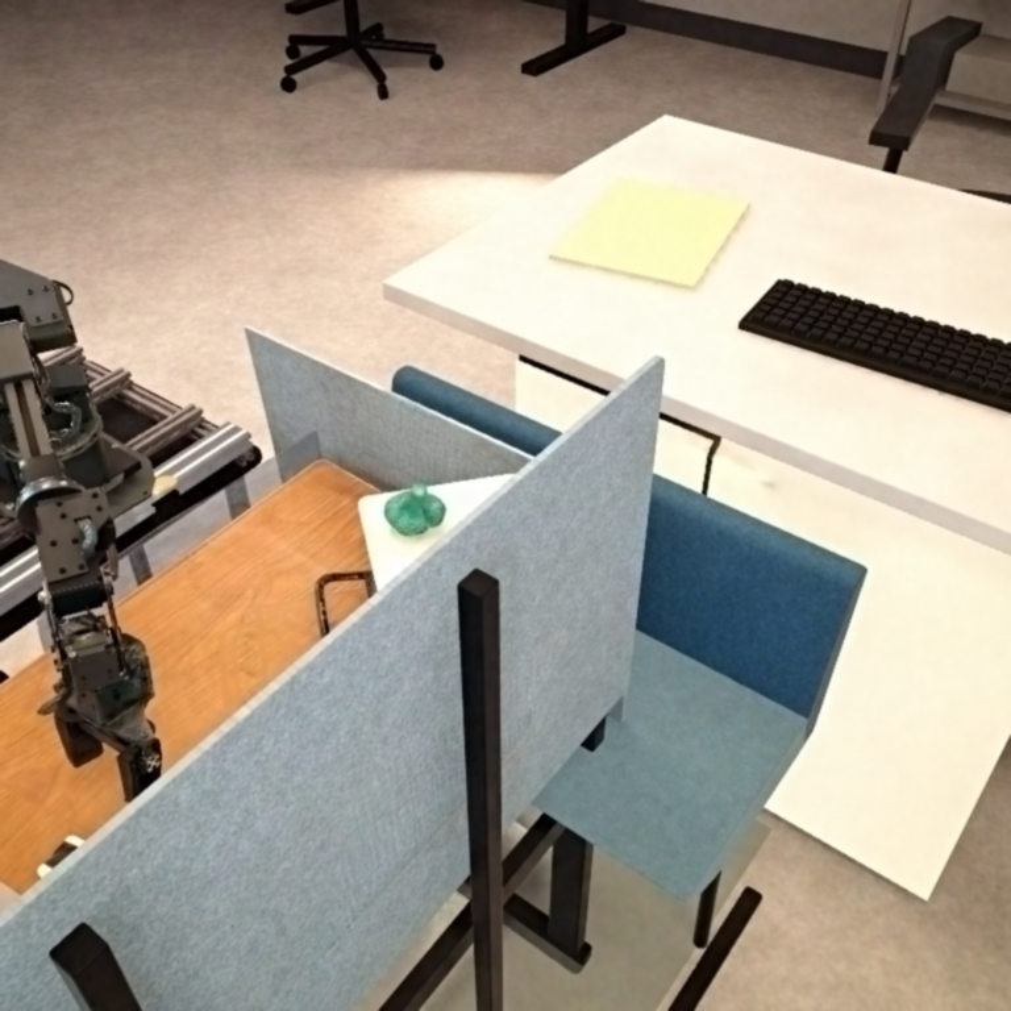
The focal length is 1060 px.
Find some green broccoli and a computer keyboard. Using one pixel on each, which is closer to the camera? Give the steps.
Green broccoli: pixel (417, 508), depth ≈ 94.0 cm
Computer keyboard: pixel (951, 356), depth ≈ 126.2 cm
Comparison: 94.0 < 126.2
Closer to the camera: green broccoli
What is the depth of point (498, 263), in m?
1.478
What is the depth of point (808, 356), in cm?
129.9
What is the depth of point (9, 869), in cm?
82.5
